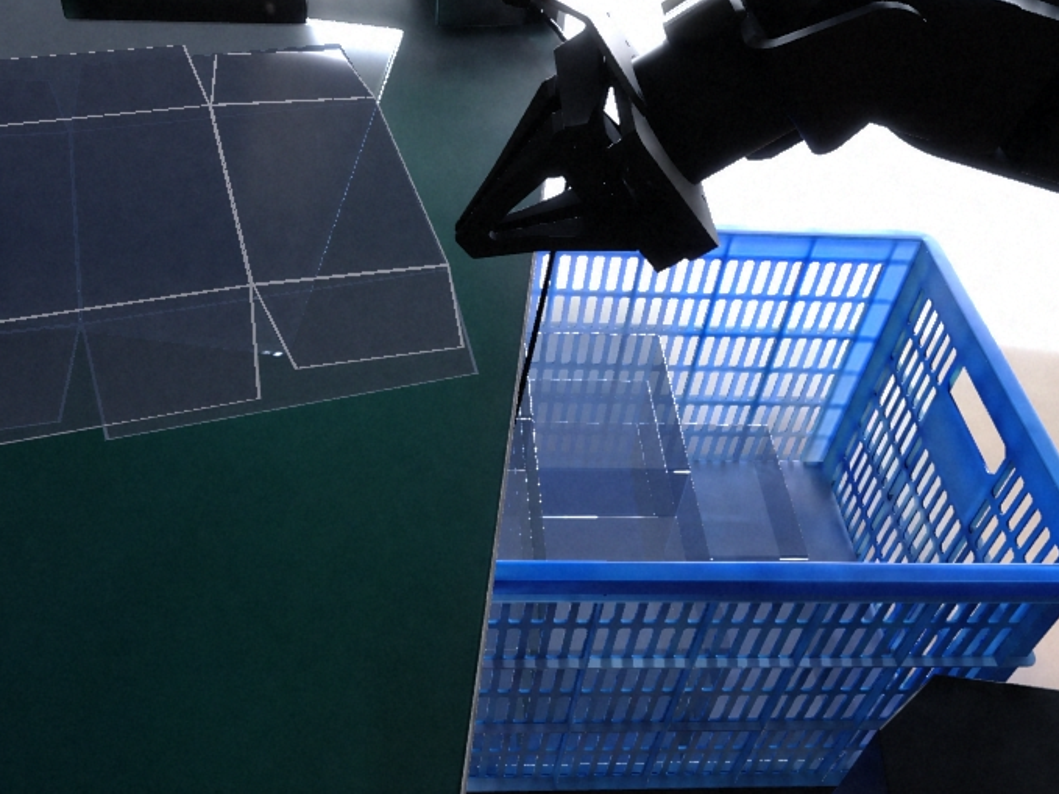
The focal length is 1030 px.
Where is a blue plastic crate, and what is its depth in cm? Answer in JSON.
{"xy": [1047, 590], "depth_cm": 83.7}
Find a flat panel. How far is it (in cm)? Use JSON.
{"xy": [67, 286], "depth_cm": 46.8}
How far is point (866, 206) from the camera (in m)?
1.89
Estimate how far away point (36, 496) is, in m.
0.40
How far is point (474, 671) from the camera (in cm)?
36.2
